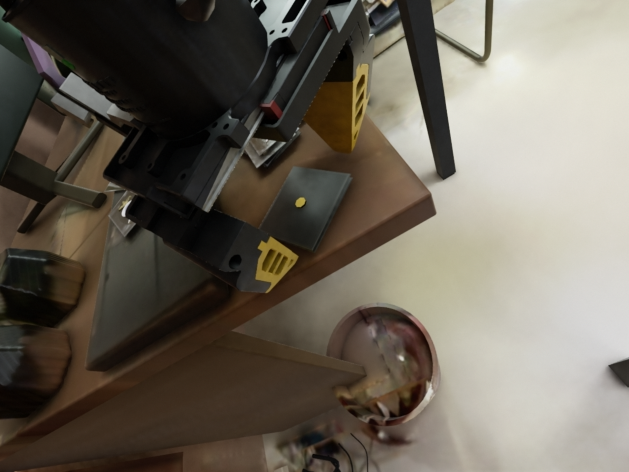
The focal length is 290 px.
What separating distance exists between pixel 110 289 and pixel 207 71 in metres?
0.234

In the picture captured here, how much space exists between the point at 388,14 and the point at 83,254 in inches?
33.39

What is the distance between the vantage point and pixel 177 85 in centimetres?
8.5

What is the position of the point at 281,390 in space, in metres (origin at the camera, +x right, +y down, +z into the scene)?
(-0.051, 0.238, 0.451)

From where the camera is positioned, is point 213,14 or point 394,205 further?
point 394,205

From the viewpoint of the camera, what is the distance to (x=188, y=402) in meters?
0.356

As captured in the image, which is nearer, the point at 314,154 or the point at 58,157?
the point at 314,154

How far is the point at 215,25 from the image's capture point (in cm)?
8.1

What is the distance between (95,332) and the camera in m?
0.229

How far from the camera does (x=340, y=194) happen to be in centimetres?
19.4

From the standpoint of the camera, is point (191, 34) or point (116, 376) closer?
point (191, 34)

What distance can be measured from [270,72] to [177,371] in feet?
0.911

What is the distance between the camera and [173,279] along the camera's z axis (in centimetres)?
21.3

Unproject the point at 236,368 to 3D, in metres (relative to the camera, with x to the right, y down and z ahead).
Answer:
(-0.085, 0.145, 0.317)

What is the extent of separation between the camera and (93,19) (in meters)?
0.068

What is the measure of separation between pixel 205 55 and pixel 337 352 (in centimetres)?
61.1

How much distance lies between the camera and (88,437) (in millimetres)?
342
